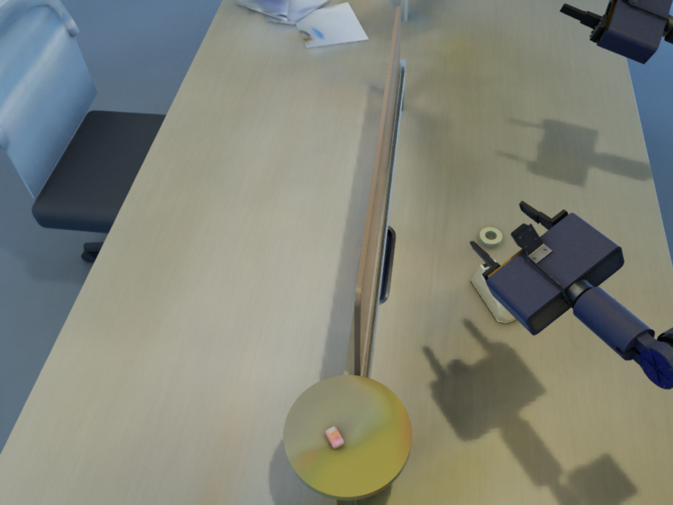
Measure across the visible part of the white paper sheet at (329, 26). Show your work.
Actual span ≈ 17.7 cm
Opposite edges: (300, 34), (358, 20)
Span in pixels = √((358 - 300)² + (34 - 20)²) = 60 px
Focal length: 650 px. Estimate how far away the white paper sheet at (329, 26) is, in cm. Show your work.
Depth = focal length · actual span / span in pixels = 650 · 17.7 / 60 = 191.8 cm
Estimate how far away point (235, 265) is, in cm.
134.7
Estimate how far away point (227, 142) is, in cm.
158.9
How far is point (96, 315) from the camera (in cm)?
128.3
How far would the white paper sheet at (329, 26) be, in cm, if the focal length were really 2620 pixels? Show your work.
Depth = focal length · actual span / span in pixels = 2620 · 17.7 / 60 = 772.9 cm
